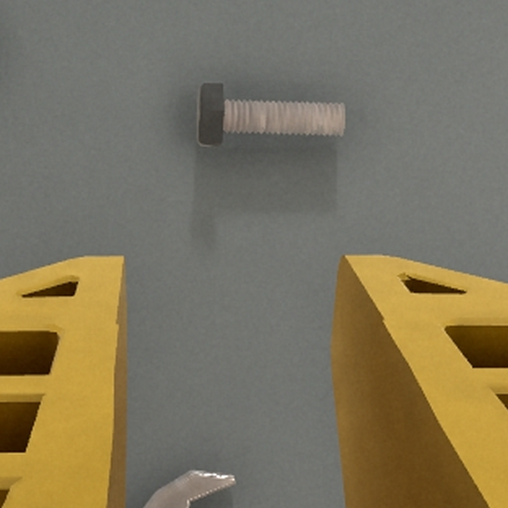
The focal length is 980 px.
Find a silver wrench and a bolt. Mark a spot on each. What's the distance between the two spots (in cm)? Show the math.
Silver wrench: pixel (197, 486), depth ≈ 16.2 cm
Bolt: pixel (321, 114), depth ≈ 16.7 cm
Gap in the image plane ≈ 6.5 cm
Depth gap = 16.7 - 16.2 = 0.5 cm
Distance = sqrt(gap in the image plane^2 + depth gap^2) = sqrt(6.5^2 + 0.5^2) = 6.5 cm
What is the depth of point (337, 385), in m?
0.097
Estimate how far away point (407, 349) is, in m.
0.068
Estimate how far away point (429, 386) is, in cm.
6.2
